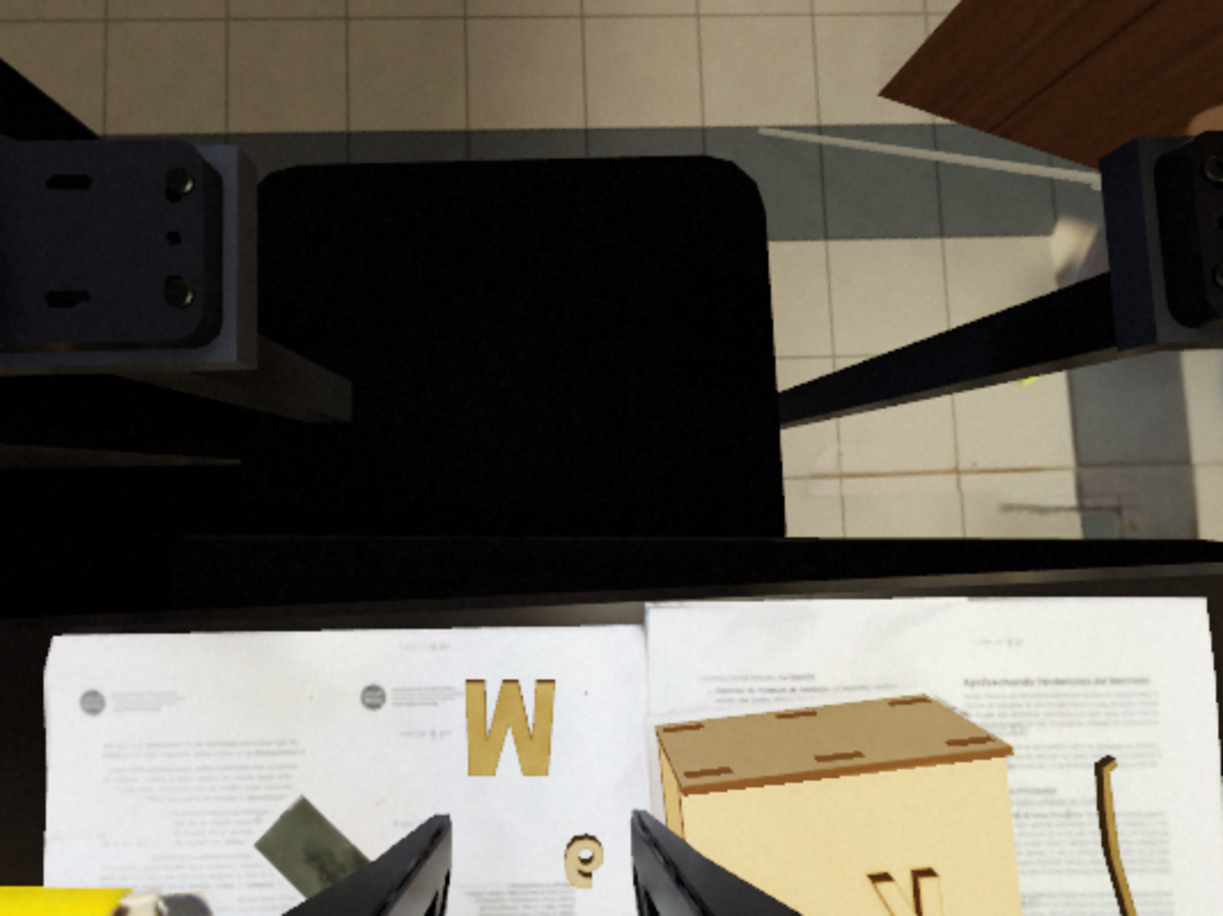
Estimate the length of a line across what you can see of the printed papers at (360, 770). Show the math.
True span ≈ 21.0 cm
Endpoints: (48, 770), (649, 770)
Span in the image = 649 - 48 = 601 px
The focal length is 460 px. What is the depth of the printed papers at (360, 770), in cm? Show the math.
Depth = focal length · true span / span in the image = 460 · 21.0 / 601 = 16.1 cm
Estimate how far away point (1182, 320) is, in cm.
17.1
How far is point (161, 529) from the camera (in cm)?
67.4
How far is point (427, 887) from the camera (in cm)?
9.1
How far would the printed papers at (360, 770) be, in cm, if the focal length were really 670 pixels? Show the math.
Depth = focal length · true span / span in the image = 670 · 21.0 / 601 = 23.4 cm
